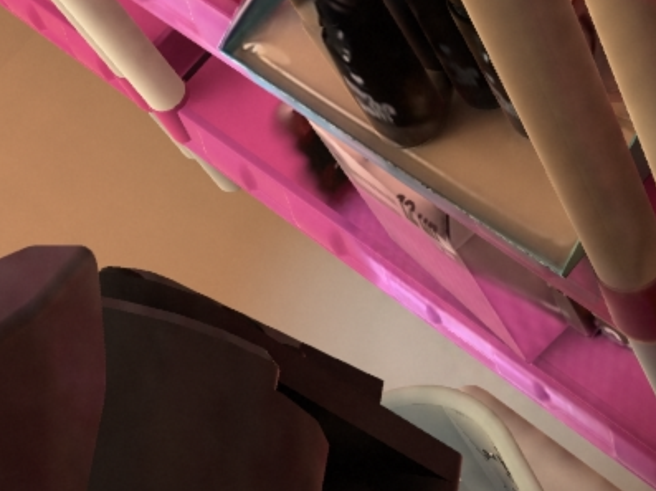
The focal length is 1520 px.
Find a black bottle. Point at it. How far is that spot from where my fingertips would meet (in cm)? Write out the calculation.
Where the fingertips would meet: at (425, 328), depth ≈ 9.9 cm
Black bottle: at (377, 86), depth ≈ 64.5 cm
Forward = object depth - fingertip depth = 64.5 - 9.9 = 54.6 cm
Right of the fingertips ≈ -1.1 cm
Down from the fingertips ≈ -4.7 cm
Straight-line distance = √(forward² + right² + down²) = √(54.6² + (-1.1)² + (-4.7)²) = 54.8 cm
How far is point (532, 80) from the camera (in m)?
0.490
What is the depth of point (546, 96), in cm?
49.8
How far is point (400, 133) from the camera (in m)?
0.674
